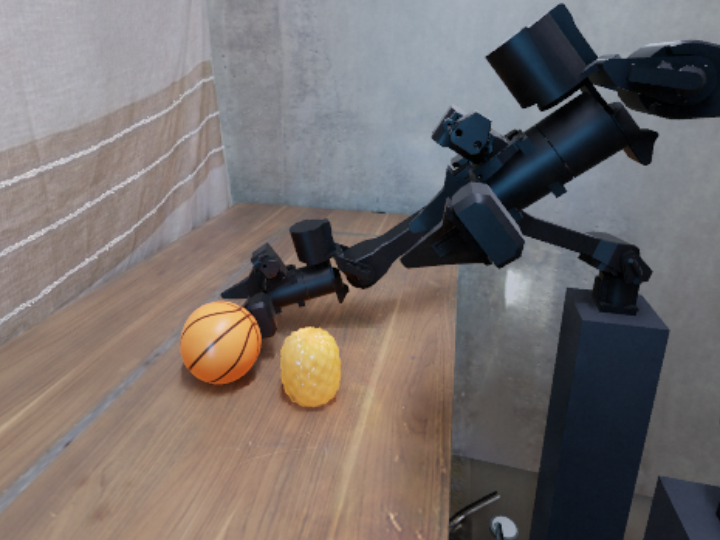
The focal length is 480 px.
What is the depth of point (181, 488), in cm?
53.1
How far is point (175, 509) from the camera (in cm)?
50.5
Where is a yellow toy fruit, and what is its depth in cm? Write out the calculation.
Location: (308, 356)
Endpoints: (310, 326), (310, 406)
Span in the image = 406 − 326 = 80 px
Real span ≈ 10.5 cm
Depth = focal length × real span ÷ span in the image = 480 × 10.5 ÷ 80 = 63.0 cm
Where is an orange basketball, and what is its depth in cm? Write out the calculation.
Location: (212, 356)
Endpoints: (179, 342), (261, 342)
Span in the image = 261 − 179 = 82 px
Real span ≈ 11.5 cm
Depth = focal length × real span ÷ span in the image = 480 × 11.5 ÷ 82 = 67.3 cm
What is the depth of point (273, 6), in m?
1.462
